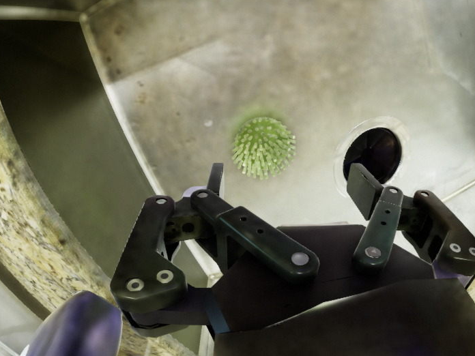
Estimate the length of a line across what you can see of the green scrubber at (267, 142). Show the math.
True span ≈ 5.9 cm
Endpoints: (242, 172), (283, 125)
Apparent span = √((283 - 242)² + (172 - 125)²) = 62 px
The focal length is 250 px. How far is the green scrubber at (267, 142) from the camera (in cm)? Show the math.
Distance = focal length · true span / apparent span = 250 · 5.9 / 62 = 23.8 cm
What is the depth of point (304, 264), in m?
0.064
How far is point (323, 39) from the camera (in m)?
0.216
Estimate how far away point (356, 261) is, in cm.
6.6
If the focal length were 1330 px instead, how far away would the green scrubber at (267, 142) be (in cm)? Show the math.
Distance = focal length · true span / apparent span = 1330 · 5.9 / 62 = 126.6 cm
